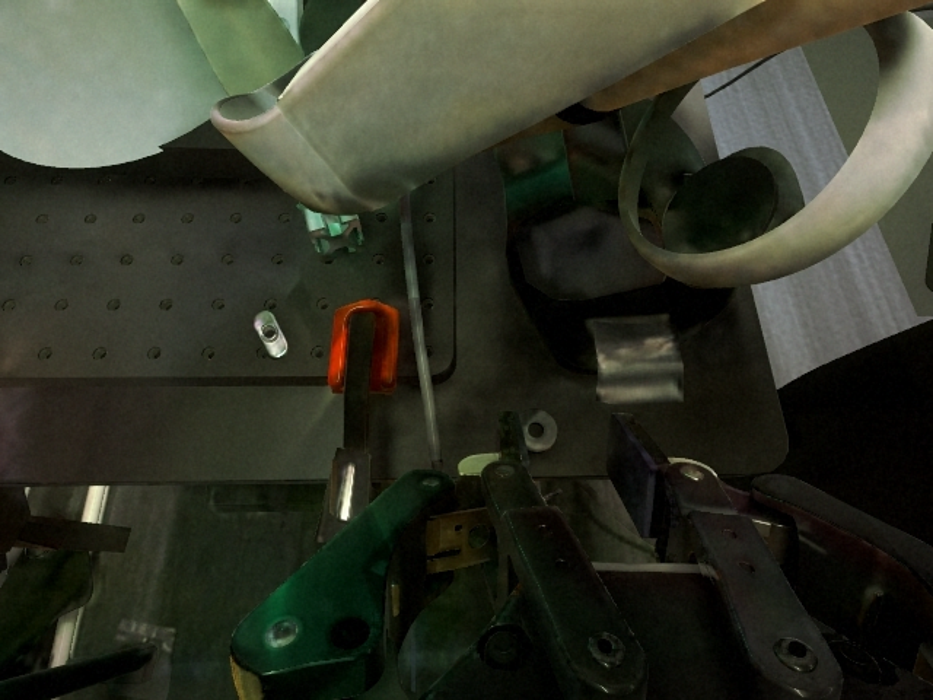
distance, fingertips to the rail nut at (277, 350) = 0.136 metres.
lateral correction for the off-white ring at (717, 206) = Right.
tool-frame move to point (747, 356) = Right by 0.105 metres, up by 0.006 metres, forward by 0.080 metres.
finger alignment to point (102, 185) = Left by 0.230 metres, up by 0.088 metres.
point (10, 387) horizontal side vs hand = Left.
end effector to the off-white ring at (717, 206) axial = 0.040 metres.
